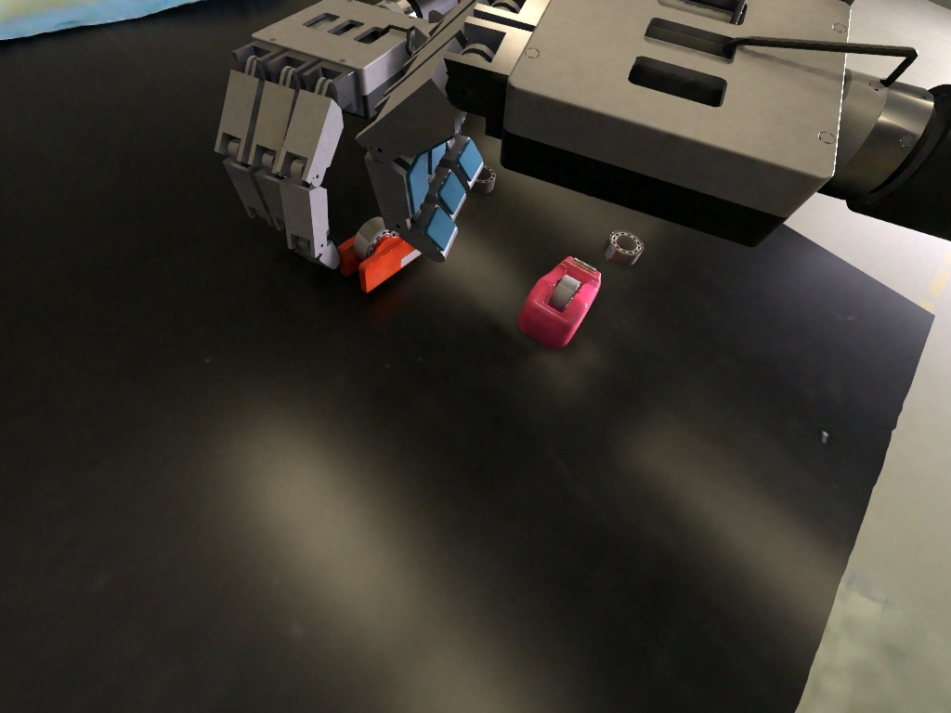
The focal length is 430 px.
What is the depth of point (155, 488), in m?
0.302
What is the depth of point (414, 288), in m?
0.431
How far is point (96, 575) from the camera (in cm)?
27.2
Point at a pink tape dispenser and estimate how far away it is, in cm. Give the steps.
Location: (556, 328)
Edge pixels: (535, 285), (585, 315)
Size in pixels = √((585 - 535)² + (315 - 285)²) = 58 px
True size ≈ 5.4 cm
Distance = focal length × true size / size in pixels = 430 × 5.4 / 58 = 40.0 cm
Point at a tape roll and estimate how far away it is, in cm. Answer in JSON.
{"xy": [618, 252], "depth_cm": 47.8}
